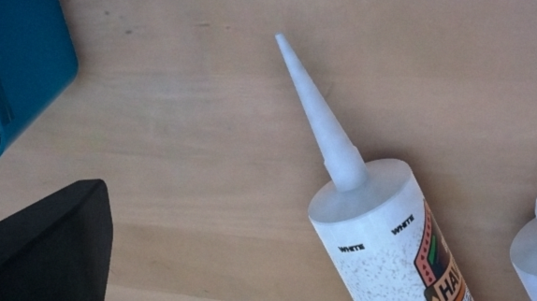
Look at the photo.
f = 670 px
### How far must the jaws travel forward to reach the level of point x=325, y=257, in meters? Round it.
0.19 meters

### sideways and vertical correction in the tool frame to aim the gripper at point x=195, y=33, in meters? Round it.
Left 0.04 meters, down 0.03 meters

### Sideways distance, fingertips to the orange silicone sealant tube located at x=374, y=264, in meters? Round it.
Right 0.03 meters

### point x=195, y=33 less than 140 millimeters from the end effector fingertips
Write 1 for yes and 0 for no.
0

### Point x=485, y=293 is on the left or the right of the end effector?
Right

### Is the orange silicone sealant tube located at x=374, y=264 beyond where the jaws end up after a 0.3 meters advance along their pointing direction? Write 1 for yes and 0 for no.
0

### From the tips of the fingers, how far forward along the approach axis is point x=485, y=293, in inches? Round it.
6 inches

